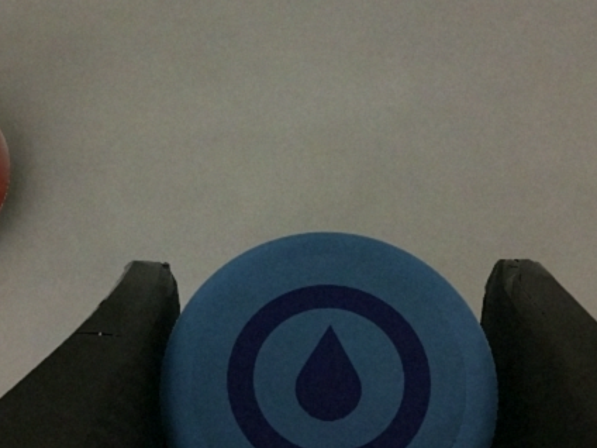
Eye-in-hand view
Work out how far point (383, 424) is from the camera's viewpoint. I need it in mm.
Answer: 95
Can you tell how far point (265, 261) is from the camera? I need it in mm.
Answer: 102
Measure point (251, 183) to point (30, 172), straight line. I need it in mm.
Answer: 65
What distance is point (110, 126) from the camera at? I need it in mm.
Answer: 319
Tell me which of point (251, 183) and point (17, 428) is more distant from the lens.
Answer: point (251, 183)
